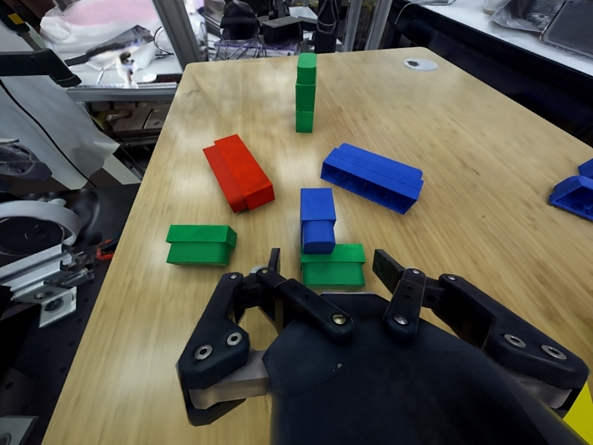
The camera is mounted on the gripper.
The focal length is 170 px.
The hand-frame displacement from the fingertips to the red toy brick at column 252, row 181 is 8.5 cm to the left, 6.8 cm up and 7.0 cm forward.
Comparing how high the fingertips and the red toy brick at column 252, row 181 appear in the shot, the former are lower.
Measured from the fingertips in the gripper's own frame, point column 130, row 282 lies 21.0 cm to the left, 3.8 cm down and 0.8 cm forward.
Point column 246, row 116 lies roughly 33.8 cm from the fingertips.
